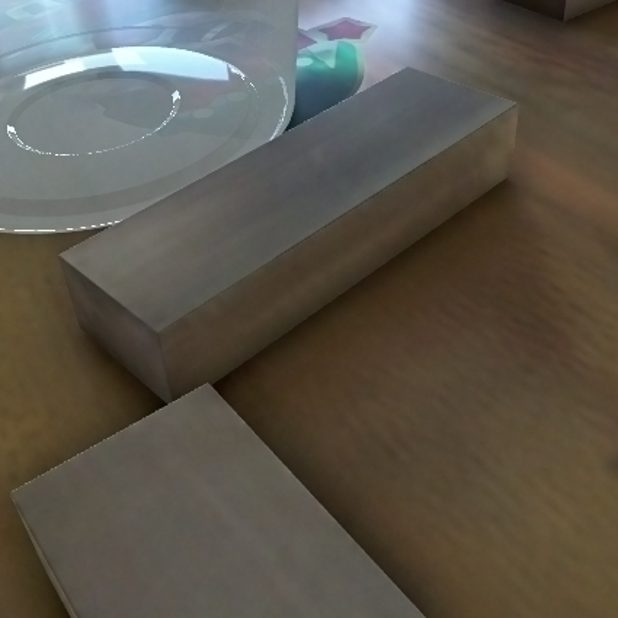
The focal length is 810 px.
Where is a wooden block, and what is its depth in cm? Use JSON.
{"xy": [207, 277], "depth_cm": 10.7}
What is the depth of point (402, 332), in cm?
11.7
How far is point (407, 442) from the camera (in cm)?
10.1
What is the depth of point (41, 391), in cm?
11.4
